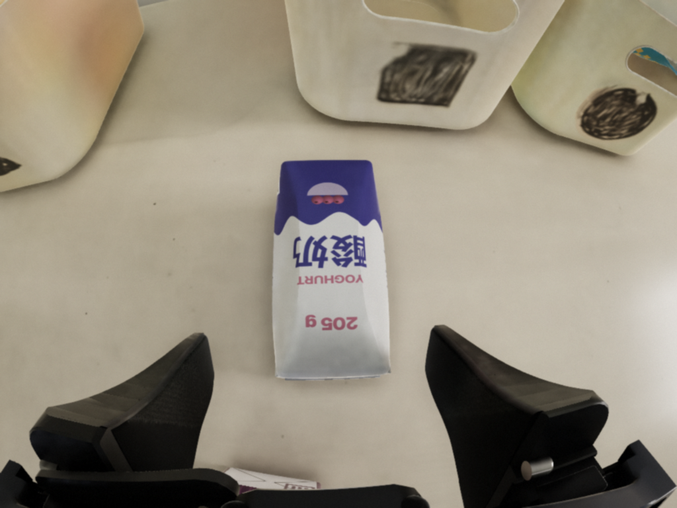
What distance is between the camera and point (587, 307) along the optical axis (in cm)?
19.1

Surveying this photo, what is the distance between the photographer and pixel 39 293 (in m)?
0.178

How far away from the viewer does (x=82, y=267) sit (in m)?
0.187

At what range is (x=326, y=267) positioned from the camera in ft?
0.463

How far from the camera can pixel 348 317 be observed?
135mm

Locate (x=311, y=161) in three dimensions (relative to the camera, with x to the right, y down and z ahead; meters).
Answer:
(-0.013, -0.044, 0.164)

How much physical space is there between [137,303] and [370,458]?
156 mm

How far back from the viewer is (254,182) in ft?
0.697

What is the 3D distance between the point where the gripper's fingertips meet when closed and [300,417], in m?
0.064

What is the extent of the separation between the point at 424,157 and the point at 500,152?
0.063 meters

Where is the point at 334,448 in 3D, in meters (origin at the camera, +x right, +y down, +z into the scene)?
(-0.002, 0.099, 0.159)

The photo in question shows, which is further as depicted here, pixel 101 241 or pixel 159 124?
pixel 159 124

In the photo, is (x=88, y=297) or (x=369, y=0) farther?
(x=369, y=0)

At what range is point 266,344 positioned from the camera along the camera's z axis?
17.7 cm

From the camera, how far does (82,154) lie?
0.209 m

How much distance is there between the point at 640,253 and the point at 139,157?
0.394 meters

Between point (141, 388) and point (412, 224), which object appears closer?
point (141, 388)

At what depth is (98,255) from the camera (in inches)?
7.49

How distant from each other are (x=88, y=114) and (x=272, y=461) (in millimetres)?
265

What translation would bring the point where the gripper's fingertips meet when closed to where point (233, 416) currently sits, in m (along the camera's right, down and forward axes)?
(-0.047, 0.048, 0.038)

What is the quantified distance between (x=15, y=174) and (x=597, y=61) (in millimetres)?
423

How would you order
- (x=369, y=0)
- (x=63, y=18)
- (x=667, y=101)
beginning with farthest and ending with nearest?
(x=369, y=0), (x=667, y=101), (x=63, y=18)

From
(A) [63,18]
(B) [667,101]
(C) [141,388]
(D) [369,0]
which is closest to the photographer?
(C) [141,388]

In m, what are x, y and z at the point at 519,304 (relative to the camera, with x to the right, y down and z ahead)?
(0.109, 0.031, 0.190)

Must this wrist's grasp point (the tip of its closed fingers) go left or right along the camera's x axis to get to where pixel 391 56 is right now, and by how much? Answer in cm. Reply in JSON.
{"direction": "right", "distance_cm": 3.6}

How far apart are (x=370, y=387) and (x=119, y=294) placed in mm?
156

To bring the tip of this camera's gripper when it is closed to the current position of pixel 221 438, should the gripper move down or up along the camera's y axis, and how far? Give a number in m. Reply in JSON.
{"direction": "down", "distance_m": 0.060}
